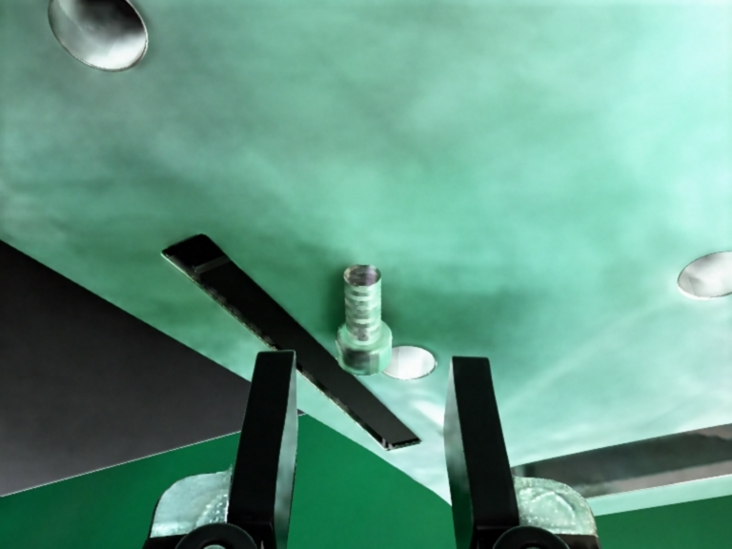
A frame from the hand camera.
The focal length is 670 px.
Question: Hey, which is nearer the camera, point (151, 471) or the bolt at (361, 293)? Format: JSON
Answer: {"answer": "bolt at (361, 293)"}

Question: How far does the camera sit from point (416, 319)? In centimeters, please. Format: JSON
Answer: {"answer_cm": 15.1}

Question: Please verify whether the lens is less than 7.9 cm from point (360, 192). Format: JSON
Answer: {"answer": false}

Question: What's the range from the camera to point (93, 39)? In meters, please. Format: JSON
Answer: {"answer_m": 0.110}

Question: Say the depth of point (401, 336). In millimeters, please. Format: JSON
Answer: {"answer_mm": 156}

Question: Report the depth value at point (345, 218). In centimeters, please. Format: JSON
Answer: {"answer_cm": 12.9}

